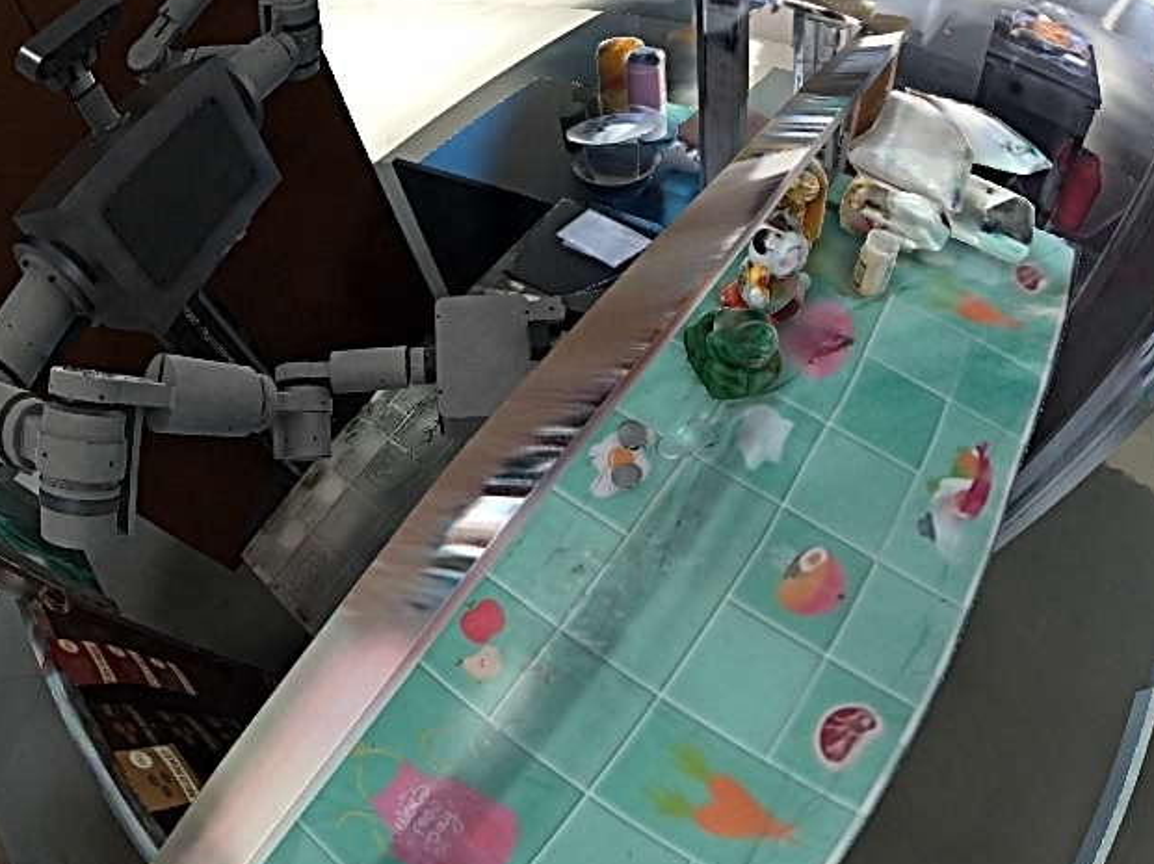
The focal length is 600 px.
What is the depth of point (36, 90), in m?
0.640
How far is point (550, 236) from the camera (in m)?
1.094
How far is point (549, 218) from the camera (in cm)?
112.5
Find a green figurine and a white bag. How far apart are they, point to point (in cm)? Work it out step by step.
Green figurine: at (753, 359), depth ≈ 52.5 cm
White bag: at (943, 166), depth ≈ 56.6 cm
Offset across the image ≈ 33.8 cm
Depth offset = 56.6 - 52.5 = 4.1 cm
Straight-line distance = √(offset across the image² + depth offset²) = √(33.8² + 4.1²) = 34.0 cm
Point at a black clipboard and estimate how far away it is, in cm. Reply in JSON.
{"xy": [584, 272], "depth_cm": 103.3}
